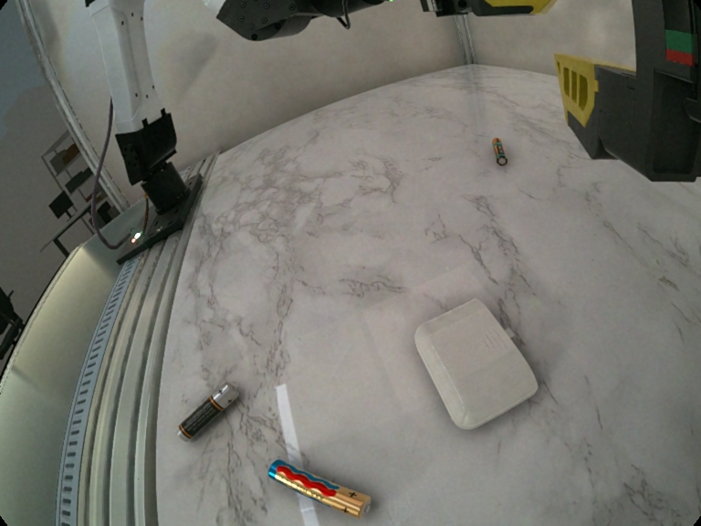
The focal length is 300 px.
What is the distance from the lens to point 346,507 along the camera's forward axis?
0.083 m

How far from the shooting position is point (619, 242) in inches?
5.20

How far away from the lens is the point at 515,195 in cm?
19.4

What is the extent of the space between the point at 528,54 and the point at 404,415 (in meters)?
0.760

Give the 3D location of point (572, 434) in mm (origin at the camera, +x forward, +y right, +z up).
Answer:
(81, 88, -68)

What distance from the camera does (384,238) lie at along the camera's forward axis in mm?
204

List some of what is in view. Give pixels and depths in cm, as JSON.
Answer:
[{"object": "dark battery", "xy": [192, 427], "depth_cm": 12.6}]

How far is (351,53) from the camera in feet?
2.009

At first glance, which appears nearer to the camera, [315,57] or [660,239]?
[660,239]

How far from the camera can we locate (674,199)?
13.1 centimetres

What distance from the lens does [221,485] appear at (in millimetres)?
107

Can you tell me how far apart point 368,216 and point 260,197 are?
0.158 m

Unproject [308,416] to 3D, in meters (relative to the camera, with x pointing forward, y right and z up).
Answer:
(0.126, -0.020, -0.072)

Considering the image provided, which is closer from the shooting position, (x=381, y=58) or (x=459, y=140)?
(x=459, y=140)

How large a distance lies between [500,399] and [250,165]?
46.0 centimetres

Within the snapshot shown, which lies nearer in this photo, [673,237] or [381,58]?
[673,237]

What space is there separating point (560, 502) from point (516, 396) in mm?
49

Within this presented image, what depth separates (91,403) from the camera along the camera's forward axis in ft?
0.559
